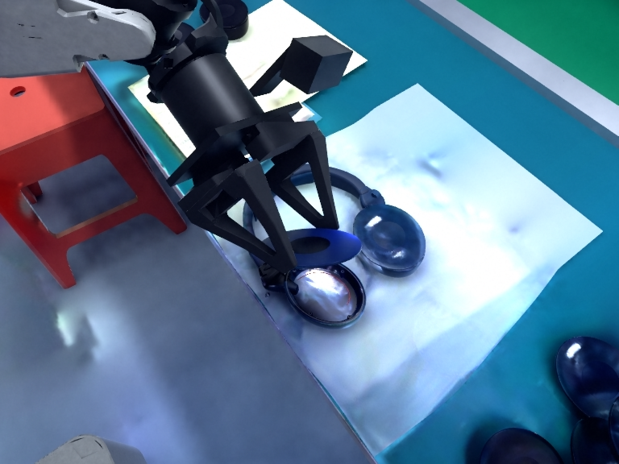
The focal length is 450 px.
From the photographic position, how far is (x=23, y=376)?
3.609 feet

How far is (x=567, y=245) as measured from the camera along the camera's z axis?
48.2 cm

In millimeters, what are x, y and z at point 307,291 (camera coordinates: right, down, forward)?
(-2, 59, 453)

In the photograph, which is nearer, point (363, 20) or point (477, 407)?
point (477, 407)

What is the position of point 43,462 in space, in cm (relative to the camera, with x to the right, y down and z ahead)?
(-45.5, 39.4, 77.5)

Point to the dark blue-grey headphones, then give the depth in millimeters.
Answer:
[388,226], 471 millimeters

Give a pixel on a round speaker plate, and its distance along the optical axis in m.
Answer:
(310, 242), 0.349 m

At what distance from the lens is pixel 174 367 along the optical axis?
3.621ft

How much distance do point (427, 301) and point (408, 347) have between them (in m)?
0.052

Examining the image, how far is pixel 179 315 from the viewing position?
117.2cm

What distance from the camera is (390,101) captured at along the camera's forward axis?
23.43 inches

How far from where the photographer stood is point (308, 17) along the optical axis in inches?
27.25

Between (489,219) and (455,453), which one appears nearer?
(455,453)

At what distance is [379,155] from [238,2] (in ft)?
1.093

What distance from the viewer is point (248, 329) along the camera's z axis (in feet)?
3.768

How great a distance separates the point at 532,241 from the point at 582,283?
6.2 cm

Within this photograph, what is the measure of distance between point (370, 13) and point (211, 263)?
0.783 metres

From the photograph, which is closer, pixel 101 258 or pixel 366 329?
pixel 366 329

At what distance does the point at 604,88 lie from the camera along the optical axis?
1.992 feet
